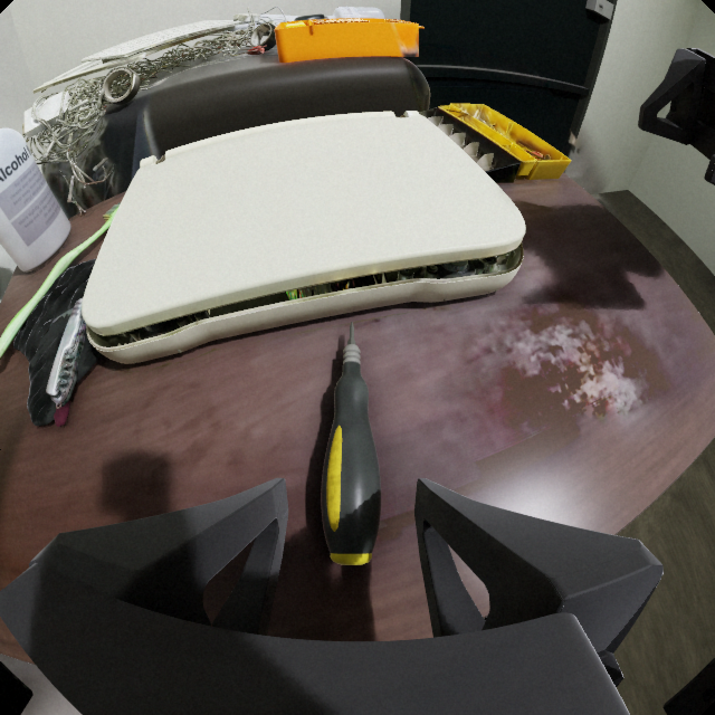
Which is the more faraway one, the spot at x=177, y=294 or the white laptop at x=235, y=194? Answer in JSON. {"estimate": "white laptop at x=235, y=194"}
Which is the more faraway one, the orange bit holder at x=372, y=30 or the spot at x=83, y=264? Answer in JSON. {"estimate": "orange bit holder at x=372, y=30"}
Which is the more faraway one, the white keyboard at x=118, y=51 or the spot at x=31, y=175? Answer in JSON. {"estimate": "white keyboard at x=118, y=51"}
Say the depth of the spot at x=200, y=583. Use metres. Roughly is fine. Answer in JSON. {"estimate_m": 0.04}
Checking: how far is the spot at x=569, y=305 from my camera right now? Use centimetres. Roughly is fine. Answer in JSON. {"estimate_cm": 19}
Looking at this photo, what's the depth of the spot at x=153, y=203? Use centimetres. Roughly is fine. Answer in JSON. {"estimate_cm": 19}
